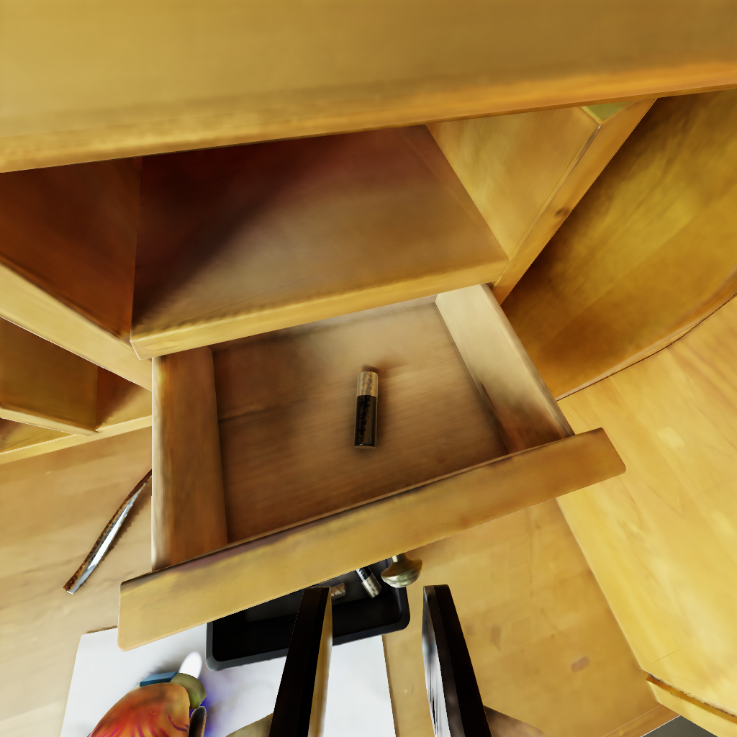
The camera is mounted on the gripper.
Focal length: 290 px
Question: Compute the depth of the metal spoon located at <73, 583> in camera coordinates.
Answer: I'd estimate 11.3 inches.

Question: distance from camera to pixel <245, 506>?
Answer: Estimated at 6.8 inches.

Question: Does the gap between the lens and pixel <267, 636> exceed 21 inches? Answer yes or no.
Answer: no

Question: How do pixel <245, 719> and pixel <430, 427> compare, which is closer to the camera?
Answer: It's pixel <430, 427>.

